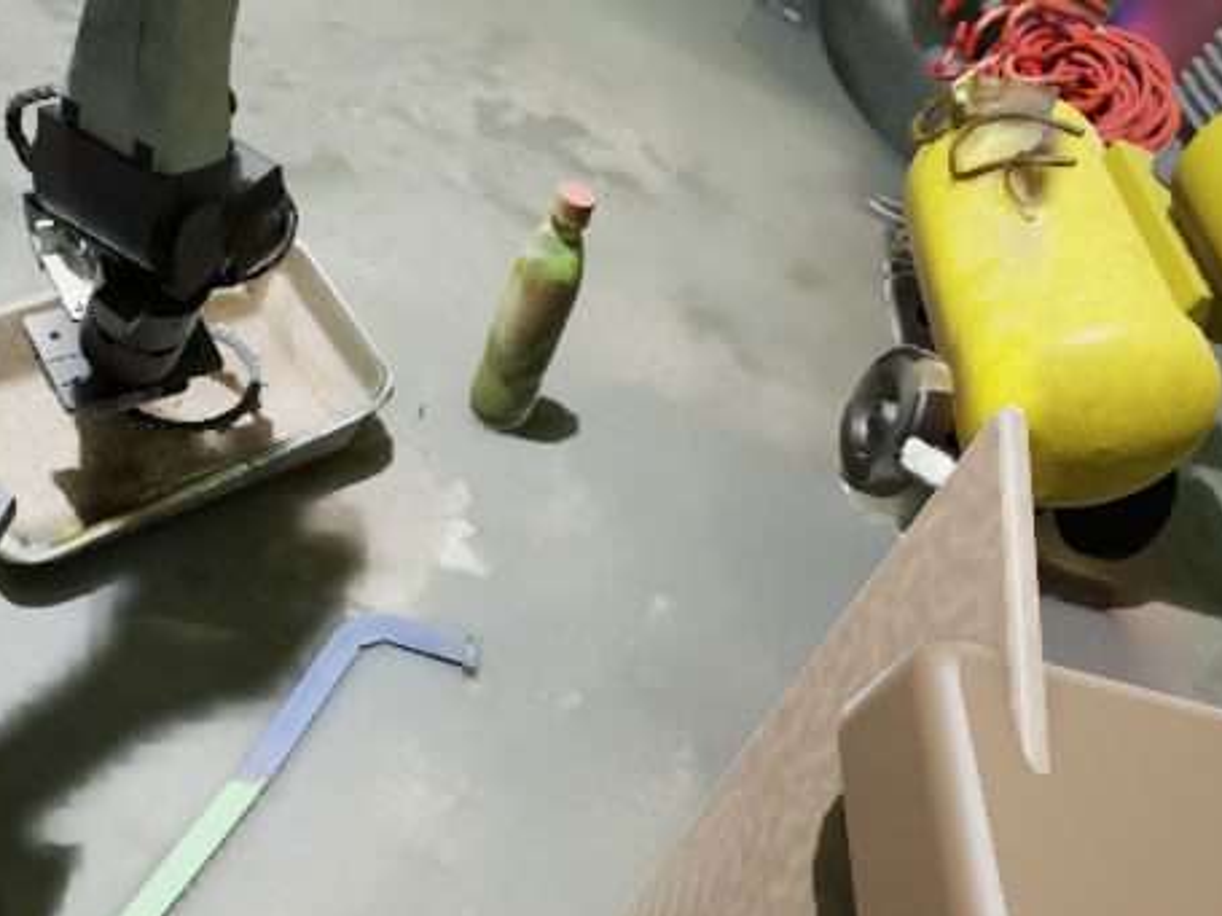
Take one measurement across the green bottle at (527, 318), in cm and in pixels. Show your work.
Physical size: about 5.7 cm
Opposite edges: (496, 308), (563, 331)
Apparent size = sqrt((563 - 496)^2 + (331 - 308)^2) = 71 px
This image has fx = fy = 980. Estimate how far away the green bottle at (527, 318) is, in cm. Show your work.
Depth = focal length * physical size / apparent size = 980 * 5.7 / 71 = 78.7 cm
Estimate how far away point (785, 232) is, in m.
1.301
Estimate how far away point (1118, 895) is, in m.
0.252
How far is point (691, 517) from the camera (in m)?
0.916
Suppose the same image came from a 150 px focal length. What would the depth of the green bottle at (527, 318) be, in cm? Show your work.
Depth = focal length * physical size / apparent size = 150 * 5.7 / 71 = 12.0 cm
